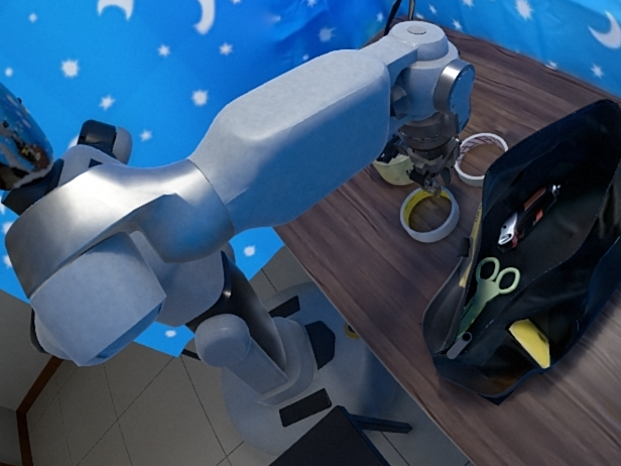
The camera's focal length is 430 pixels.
- Distance of pixel (274, 315) from the lens (millimeters)?
- 1398 mm.
- What's the camera depth reading for the green scissors at (483, 289) (millimeters)?
- 567 mm.
- camera to the white tape roll at (414, 200) distance pls
[millimeters]
- 702 mm.
- From the camera's point of view, how much farther is pixel (534, 93) than pixel (16, 241) (millimeters)?
- 434 mm.
- how far away is the white tape roll at (414, 200) from pixel (568, 188)
[millimeters]
- 256 mm.
